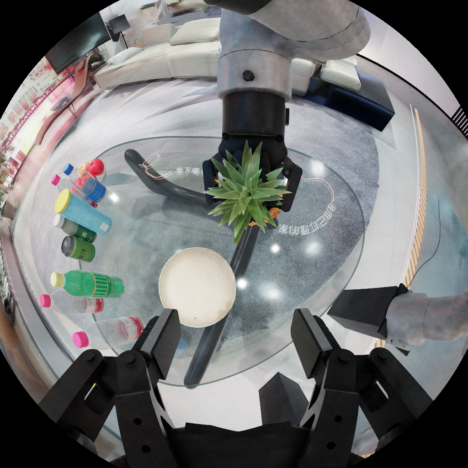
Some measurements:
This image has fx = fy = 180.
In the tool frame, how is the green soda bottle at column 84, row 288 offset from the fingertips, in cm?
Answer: left: 32 centimeters, then down: 10 centimeters, then forward: 16 centimeters
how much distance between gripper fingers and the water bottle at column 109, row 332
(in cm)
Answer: 32 centimeters
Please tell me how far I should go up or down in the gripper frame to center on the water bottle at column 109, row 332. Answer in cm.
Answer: down: 17 centimeters
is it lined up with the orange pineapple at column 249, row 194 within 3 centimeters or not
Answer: no
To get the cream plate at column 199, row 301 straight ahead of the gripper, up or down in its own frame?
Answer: down
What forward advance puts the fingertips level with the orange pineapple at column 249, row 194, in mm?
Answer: 120 millimeters
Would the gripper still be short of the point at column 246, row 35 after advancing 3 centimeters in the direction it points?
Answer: yes
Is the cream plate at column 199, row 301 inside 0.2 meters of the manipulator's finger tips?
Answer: no
